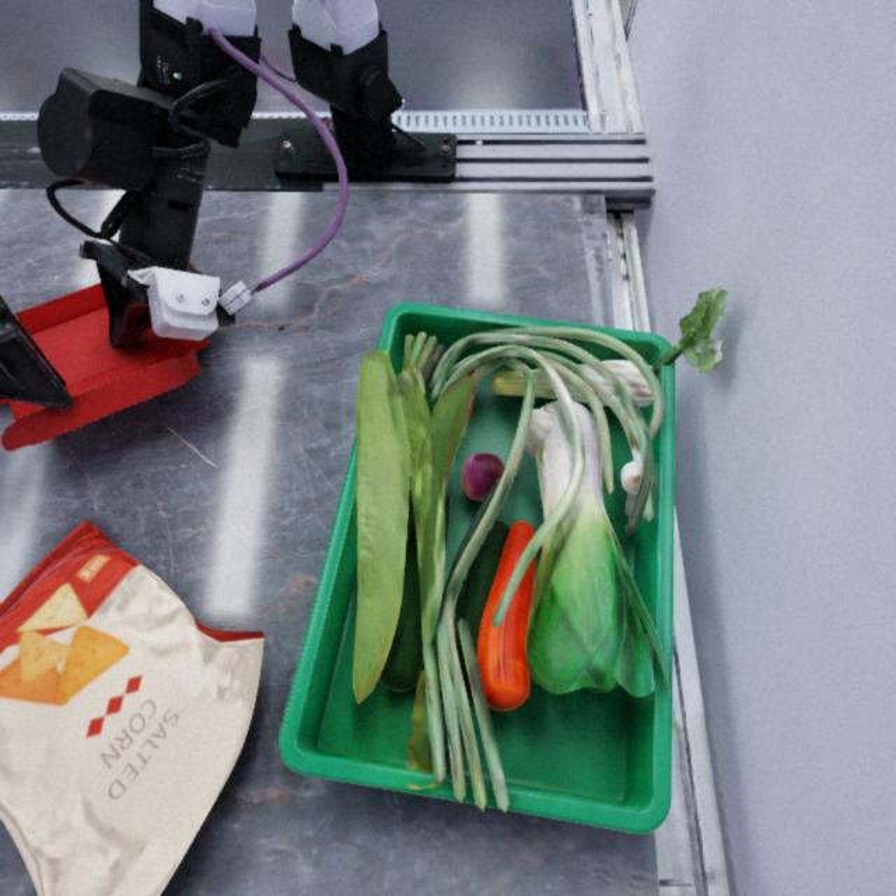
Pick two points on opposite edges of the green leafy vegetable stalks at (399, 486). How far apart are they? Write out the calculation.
Real size ≈ 25.5 cm
Opposite edges: (368, 694), (418, 368)
Size in pixels = √((418 − 368)² + (694 − 368)²) = 330 px
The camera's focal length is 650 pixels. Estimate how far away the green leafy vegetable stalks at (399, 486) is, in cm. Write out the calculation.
Distance from the camera = focal length × real size ÷ size in pixels = 650 × 25.5 ÷ 330 = 50.2 cm
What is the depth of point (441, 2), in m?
0.865
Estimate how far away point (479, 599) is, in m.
0.487
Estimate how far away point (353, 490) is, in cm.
48.4
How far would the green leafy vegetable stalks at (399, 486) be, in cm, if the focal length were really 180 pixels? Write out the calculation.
Distance from the camera = focal length × real size ÷ size in pixels = 180 × 25.5 ÷ 330 = 13.9 cm
